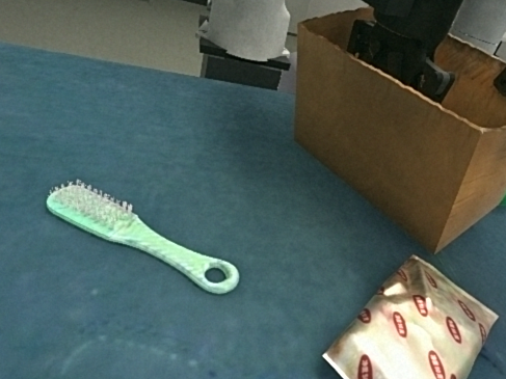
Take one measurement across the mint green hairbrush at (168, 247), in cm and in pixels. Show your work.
Real size ≈ 16.3 cm
Edge pixels: (54, 190), (237, 281)
Apparent size = √((237 − 54)² + (281 − 190)²) = 204 px
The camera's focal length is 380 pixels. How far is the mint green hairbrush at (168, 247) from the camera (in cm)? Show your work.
Distance from the camera = focal length × real size ÷ apparent size = 380 × 16.3 ÷ 204 = 30.4 cm
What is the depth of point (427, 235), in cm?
38.2
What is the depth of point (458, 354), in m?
0.263
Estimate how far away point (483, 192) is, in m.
0.353
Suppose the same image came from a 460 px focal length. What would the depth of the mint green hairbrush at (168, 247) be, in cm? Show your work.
Distance from the camera = focal length × real size ÷ apparent size = 460 × 16.3 ÷ 204 = 36.8 cm
